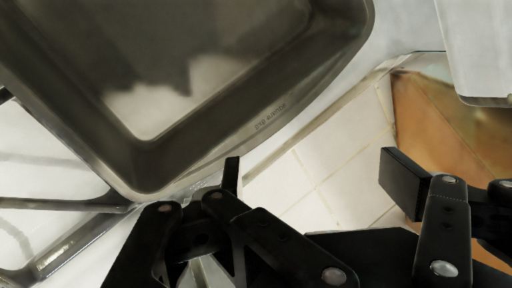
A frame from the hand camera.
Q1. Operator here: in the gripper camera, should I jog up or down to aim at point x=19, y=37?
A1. Up.

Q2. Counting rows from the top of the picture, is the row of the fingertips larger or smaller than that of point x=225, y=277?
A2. Smaller.

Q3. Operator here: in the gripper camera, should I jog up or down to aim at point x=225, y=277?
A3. Down.

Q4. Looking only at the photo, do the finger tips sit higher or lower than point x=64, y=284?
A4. Higher.

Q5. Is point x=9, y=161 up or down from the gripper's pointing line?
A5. Down.

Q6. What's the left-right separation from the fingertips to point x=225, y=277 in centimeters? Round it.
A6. Left: 5 centimeters.

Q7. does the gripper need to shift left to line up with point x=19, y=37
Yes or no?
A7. Yes.

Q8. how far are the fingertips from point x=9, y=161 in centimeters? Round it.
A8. 25 centimeters.

